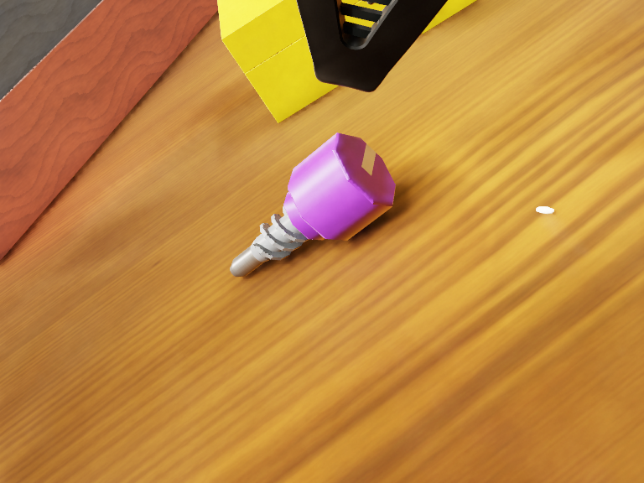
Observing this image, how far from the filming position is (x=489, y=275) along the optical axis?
258 millimetres

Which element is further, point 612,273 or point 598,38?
point 598,38

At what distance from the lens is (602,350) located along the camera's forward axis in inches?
8.48

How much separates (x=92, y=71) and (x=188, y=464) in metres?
0.310

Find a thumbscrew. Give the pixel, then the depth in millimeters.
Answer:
(322, 211), 297 millimeters

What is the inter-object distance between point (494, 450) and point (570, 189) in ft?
0.276

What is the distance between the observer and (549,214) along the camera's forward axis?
0.868ft

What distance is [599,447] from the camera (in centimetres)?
19.5

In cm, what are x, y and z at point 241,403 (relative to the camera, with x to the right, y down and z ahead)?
(-2.1, 4.1, 27.4)

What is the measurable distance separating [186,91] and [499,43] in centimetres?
20.4

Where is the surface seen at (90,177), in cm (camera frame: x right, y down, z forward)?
(-10.8, -3.0, 49.9)

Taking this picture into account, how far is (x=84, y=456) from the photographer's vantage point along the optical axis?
296 millimetres

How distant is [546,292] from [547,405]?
3.6 centimetres

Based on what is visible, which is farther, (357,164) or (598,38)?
(598,38)

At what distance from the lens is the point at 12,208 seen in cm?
47.8

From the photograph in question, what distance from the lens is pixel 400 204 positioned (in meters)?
0.311

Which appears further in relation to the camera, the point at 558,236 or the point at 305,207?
the point at 305,207

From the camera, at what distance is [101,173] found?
49.5 centimetres
